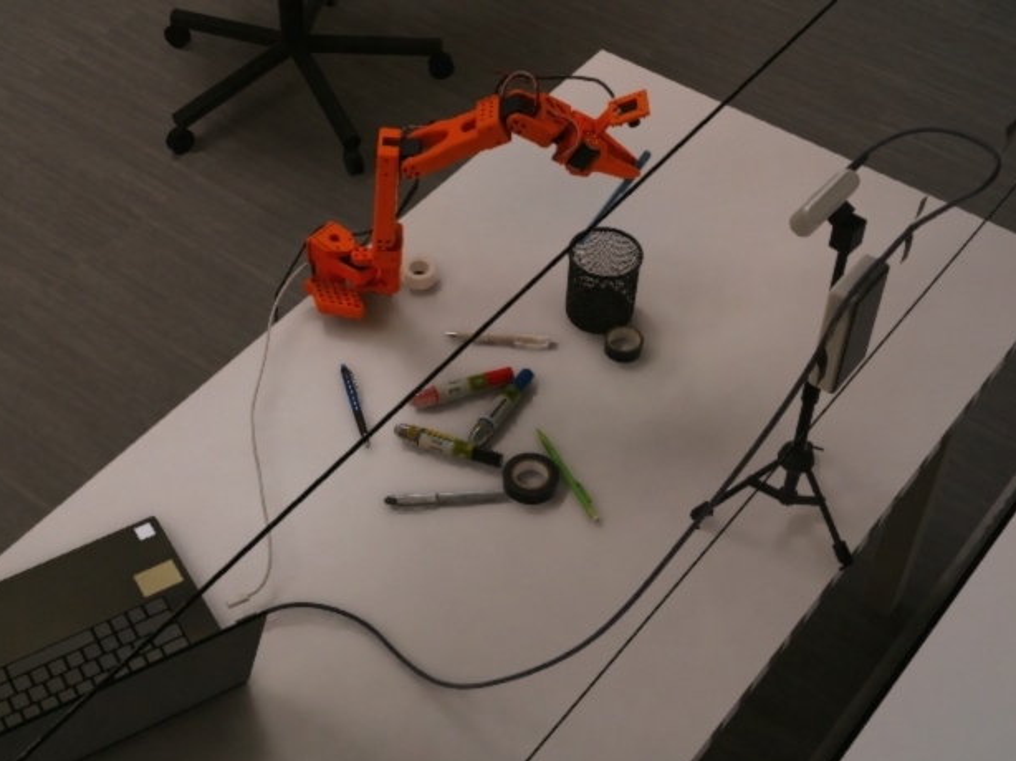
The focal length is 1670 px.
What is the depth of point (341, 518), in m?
1.877
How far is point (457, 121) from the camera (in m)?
1.891
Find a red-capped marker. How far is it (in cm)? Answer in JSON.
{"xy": [426, 394], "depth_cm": 197.4}
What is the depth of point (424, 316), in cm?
209.0
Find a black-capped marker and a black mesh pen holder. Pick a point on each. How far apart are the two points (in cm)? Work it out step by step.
Black-capped marker: at (450, 442), depth ≈ 192.3 cm
Black mesh pen holder: at (596, 316), depth ≈ 204.0 cm
Gap across the image ≈ 23.5 cm
Depth gap = 204.0 - 192.3 = 11.7 cm
Distance = √(gap across the image² + depth gap²) = √(23.5² + 11.7²) = 26.3 cm
